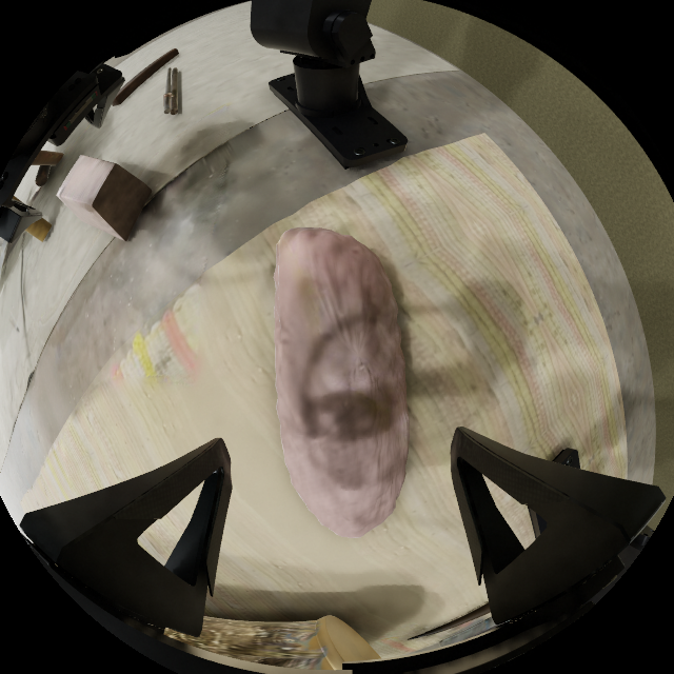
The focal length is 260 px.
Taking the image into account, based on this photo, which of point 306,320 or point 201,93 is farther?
point 201,93

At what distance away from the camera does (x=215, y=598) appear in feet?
0.528

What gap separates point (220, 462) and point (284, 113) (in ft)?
1.096

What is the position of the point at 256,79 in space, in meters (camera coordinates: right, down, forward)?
(-0.116, -0.371, 0.222)

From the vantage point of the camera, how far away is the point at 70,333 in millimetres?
192

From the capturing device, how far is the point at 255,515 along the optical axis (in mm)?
174

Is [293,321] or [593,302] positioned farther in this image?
[593,302]

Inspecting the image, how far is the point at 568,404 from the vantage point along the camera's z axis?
0.179 meters

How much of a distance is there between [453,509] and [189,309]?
28.6cm

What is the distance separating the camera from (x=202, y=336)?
188 millimetres

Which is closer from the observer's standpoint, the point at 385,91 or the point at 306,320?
the point at 306,320

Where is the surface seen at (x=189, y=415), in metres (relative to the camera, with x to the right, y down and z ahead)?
(-0.123, 0.065, 0.182)

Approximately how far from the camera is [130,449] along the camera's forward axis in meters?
0.179

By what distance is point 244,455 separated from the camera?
0.179m

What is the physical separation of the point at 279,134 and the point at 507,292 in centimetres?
27.6

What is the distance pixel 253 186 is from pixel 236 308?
11.8 cm

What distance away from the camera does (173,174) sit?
0.676 ft
